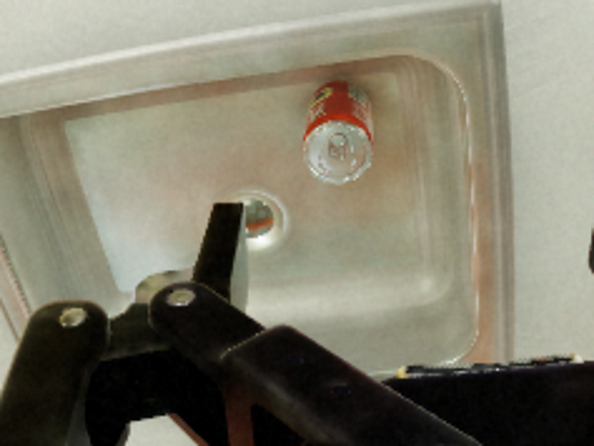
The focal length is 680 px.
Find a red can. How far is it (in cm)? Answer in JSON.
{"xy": [344, 106], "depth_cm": 54.2}
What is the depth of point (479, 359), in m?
0.59
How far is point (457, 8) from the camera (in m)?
0.46
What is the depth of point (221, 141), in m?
0.64
